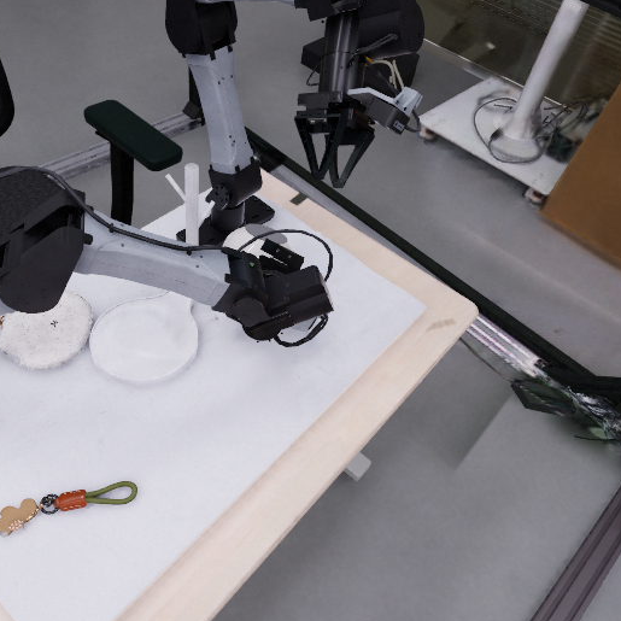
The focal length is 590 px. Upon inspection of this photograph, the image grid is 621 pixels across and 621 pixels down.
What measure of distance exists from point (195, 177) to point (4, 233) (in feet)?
2.324

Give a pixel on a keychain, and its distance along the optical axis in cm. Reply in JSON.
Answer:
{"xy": [78, 498], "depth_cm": 76.1}

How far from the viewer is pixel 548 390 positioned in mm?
1766

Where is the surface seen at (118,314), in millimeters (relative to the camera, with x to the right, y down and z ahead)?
(-316, 7, 969)

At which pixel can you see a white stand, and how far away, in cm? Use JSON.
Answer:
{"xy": [170, 335], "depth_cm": 95.5}

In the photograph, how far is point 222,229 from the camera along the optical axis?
1.116m

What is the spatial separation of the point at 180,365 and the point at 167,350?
40 mm

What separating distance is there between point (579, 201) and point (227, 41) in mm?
1771

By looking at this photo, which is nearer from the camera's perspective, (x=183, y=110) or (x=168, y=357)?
(x=168, y=357)

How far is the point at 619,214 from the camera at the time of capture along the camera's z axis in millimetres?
2202

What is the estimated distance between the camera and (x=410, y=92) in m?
0.736

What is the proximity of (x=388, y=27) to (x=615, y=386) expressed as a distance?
52.95 inches

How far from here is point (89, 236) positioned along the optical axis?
0.636 meters

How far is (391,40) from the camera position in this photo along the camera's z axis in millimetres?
690

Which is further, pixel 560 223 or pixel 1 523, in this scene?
pixel 560 223

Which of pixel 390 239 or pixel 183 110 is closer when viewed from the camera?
pixel 390 239

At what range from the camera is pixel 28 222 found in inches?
26.35

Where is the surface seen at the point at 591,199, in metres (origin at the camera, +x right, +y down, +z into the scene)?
(1.047, -0.412, 2.236)

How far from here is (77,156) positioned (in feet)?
7.153
